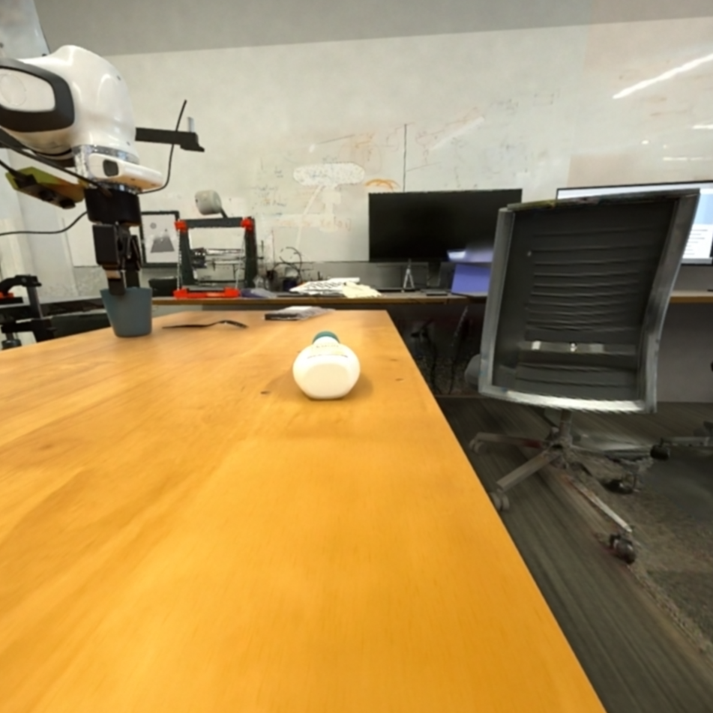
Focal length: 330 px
Is the dark blue cup at <138, 310> farther from the camera than the spot at pixel <63, 666>, or is it the other way around?
a: the spot at pixel <63, 666>
b: the dark blue cup at <138, 310>
-> b: the dark blue cup at <138, 310>
Is the clear plastic bag at <278, 316> farther from the camera than the white bottle at <325, 357>, or is it the other way around?
a: the white bottle
b: the clear plastic bag
-> b: the clear plastic bag
Is the spot at pixel <159, 699> farther from the camera than the spot at pixel <106, 340>, or is it the other way around?
a: the spot at pixel <106, 340>
b: the spot at pixel <159, 699>
-> a: the spot at pixel <106, 340>
Is the spot at pixel <43, 677> farther from the camera than the spot at pixel <401, 516>, or is it the other way around?
a: the spot at pixel <401, 516>
b: the spot at pixel <43, 677>
-> a: the spot at pixel <401, 516>
Is the spot at pixel <4, 702> farther from the camera than the spot at pixel <154, 387>, or is it the other way around?
a: the spot at pixel <154, 387>
b: the spot at pixel <4, 702>
-> a: the spot at pixel <154, 387>
How far do you reckon the spot at pixel <159, 699> is from the spot at pixel <43, 677>?
a: 0.018 m
b: 0.035 m
-> b: 0.035 m
